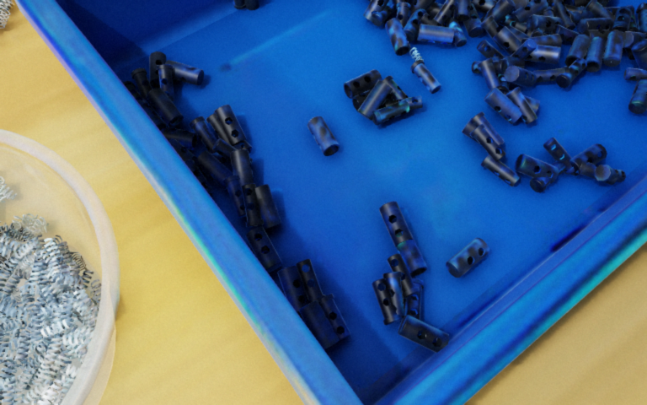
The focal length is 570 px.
[INFO] point (379, 61)/the silver coil springs at (54, 306) closer to camera: the silver coil springs at (54, 306)
[INFO] the dark sleeve at (473, 258) depth (from camera): 9 inches
[INFO] measured distance point (443, 381) to point (634, 369): 4 inches
[INFO] 3D distance between the silver coil springs at (54, 306) and the dark sleeve at (473, 258): 7 inches
[INFO] Euclidean distance point (410, 285) to point (379, 61): 5 inches
